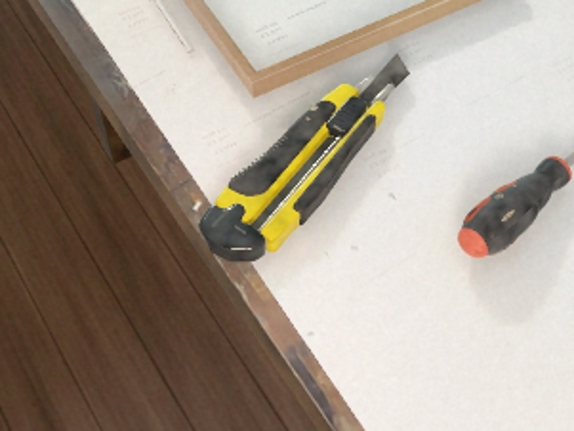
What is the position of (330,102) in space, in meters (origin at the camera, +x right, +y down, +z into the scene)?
(0.027, -0.071, 0.565)

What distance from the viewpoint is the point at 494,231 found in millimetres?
502

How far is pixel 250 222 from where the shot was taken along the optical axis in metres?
0.520

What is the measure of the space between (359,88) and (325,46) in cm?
3.8

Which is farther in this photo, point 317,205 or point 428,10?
point 428,10

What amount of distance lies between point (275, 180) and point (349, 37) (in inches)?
4.92

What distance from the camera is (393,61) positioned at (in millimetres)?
593

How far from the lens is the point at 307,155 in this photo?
1.791 feet

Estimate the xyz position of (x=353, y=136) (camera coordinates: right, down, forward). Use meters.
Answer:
(0.041, -0.048, 0.550)

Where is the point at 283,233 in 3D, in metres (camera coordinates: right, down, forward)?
(-0.002, 0.010, 0.516)

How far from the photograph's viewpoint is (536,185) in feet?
1.717

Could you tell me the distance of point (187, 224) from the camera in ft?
1.789

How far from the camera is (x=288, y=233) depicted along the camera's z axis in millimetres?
524

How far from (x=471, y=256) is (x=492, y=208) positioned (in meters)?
0.029

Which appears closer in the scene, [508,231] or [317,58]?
[508,231]

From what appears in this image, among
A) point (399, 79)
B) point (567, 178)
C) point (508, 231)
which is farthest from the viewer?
point (399, 79)

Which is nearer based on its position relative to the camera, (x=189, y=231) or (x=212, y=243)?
(x=212, y=243)

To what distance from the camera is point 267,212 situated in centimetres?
52.5

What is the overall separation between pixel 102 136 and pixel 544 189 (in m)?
0.995

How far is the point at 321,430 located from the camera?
489 millimetres

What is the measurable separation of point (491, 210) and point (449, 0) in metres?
0.181

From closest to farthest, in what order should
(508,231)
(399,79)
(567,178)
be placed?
(508,231)
(567,178)
(399,79)

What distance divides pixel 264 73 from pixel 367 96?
0.067m
